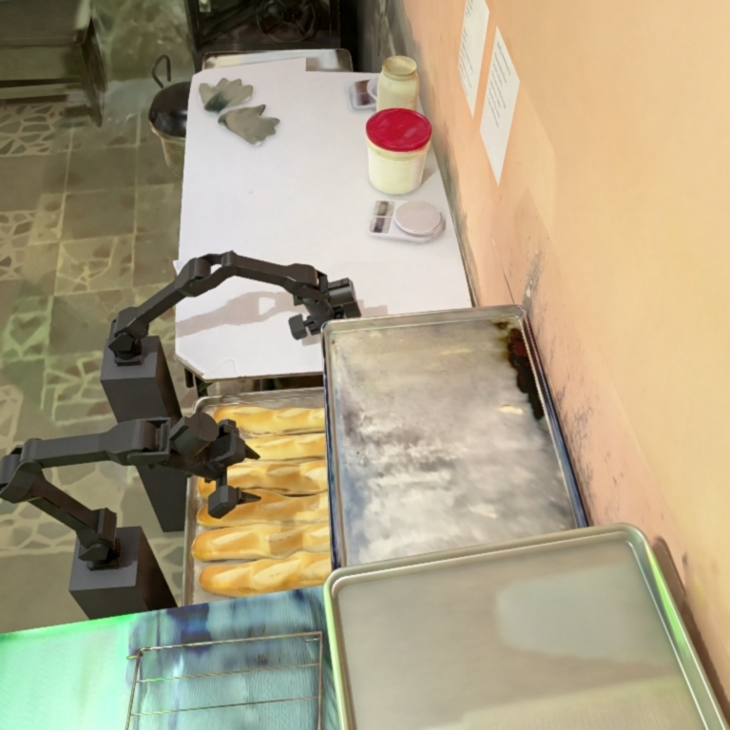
> How far is the silver tray at (547, 639) from me, looking through this camera?
a. 0.55m b. 1.01m
b.
> Find the distance between the grey glove at (225, 88) and the camera.
a. 2.76m b. 13.89m c. 4.72m d. 8.10m
a.
> Tell which is farther away: the cream bucket at (403, 177) or the paper sheet at (470, 43).
a. the paper sheet b. the cream bucket
b.
> camera to the point at (624, 351) distance pls
a. 1.21m b. 0.64m
a.
> What is the distance between the camera and the point at (229, 288)?
a. 2.18m b. 1.21m c. 3.94m
a.
> Compare the depth of the point at (37, 639) and the point at (240, 465); which is closer to the camera?
a. the point at (37, 639) b. the point at (240, 465)
a.
